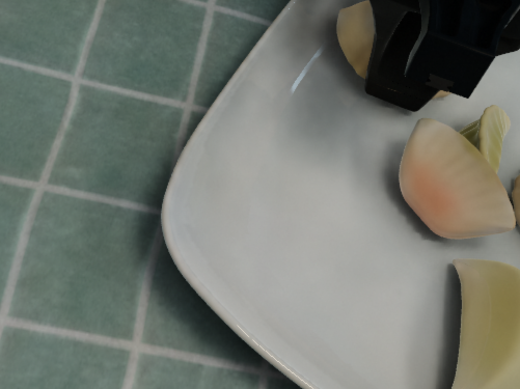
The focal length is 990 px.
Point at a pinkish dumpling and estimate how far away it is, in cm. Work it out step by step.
Position in the image: (443, 191)
Edge pixels: (408, 136), (490, 234)
Span in the image = √((490 - 408)² + (234 - 136)²) = 128 px
Real span ≈ 4.3 cm
Depth = focal length × real span / span in the image = 990 × 4.3 / 128 = 33.3 cm
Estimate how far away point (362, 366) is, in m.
0.30
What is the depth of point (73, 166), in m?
0.32
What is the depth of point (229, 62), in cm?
36.8
